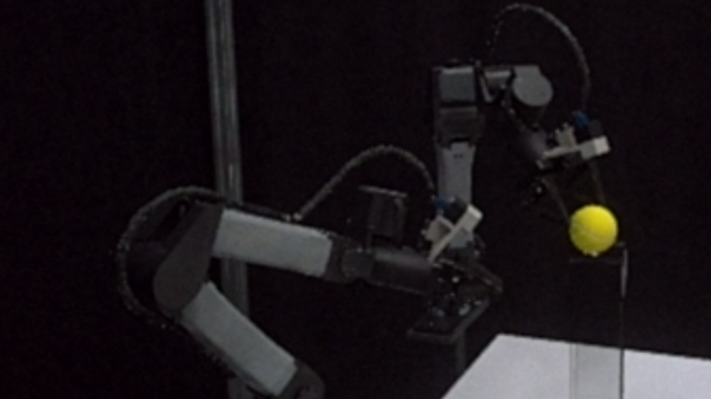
(1) From the camera, how far is the clear plastic long tray @ (606, 315), in meters? Just the number.
Solution: 1.46
(2) camera to point (583, 140) longer than camera to point (231, 385)?
Solution: No
(3) Which is nearer to the camera, would you say: point (380, 368) or point (389, 267)?
Solution: point (389, 267)
(4) Distance from camera: which is greater, point (260, 277) or point (1, 389)?
Solution: point (260, 277)
(5) What's the length of the vector from point (389, 267) to the clear plastic long tray @ (606, 315), in meters? Just the number.
Solution: 0.32
(6) Using depth, how far is point (260, 277) from point (583, 140), in meters? Just the number.
Solution: 1.65
(7) Guess how far point (619, 222) is from the lens. Use meters. Just the number.
Solution: 2.63
